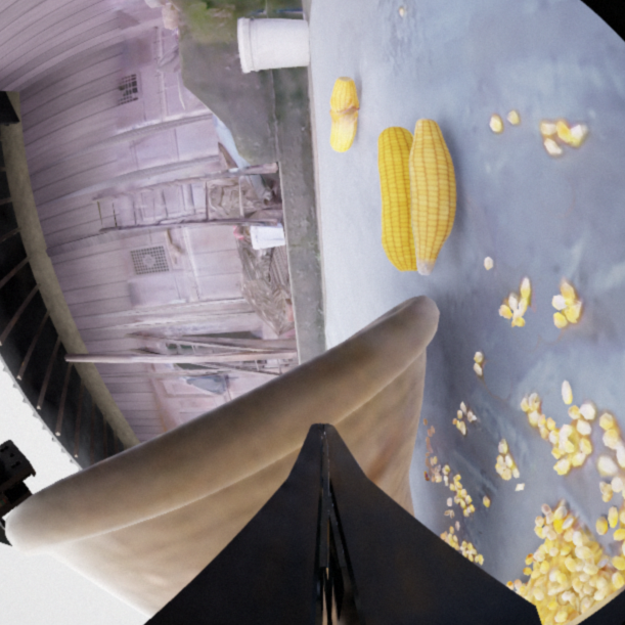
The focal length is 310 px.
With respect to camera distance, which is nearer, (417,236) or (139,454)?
(139,454)

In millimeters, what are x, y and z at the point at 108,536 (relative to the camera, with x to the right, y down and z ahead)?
(-114, 127, 116)

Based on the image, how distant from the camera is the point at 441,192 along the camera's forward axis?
0.234m

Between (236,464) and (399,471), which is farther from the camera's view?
(399,471)

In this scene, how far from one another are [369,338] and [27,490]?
31.4 cm

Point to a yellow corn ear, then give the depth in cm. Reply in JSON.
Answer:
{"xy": [346, 96], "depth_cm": 47.3}

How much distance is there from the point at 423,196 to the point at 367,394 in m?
0.180

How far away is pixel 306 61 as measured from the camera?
1.136 meters

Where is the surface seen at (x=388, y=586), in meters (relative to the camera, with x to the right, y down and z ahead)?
(0.010, 0.035, 0.028)

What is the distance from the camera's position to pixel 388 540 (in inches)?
1.48

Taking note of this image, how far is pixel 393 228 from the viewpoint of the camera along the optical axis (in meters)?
0.305

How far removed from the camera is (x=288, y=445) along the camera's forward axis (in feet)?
0.416

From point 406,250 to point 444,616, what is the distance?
311mm

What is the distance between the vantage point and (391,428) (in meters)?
0.187

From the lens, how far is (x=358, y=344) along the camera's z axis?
6.35 inches

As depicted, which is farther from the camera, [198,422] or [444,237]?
[444,237]

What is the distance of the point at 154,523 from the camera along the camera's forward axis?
12.1 cm

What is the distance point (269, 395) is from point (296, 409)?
13 mm

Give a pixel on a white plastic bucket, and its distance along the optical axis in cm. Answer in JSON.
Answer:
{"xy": [278, 46], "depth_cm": 104.1}
